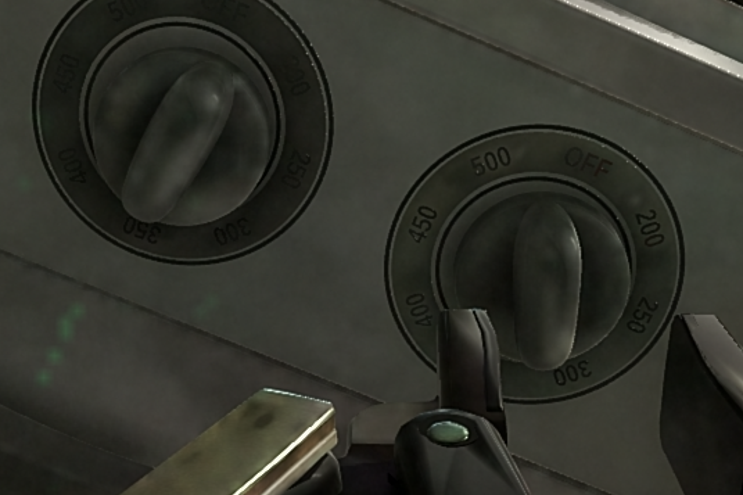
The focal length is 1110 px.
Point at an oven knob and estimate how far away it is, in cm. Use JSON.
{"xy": [562, 294], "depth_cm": 19.9}
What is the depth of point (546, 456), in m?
0.235
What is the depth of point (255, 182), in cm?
21.3
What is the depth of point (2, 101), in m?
0.218
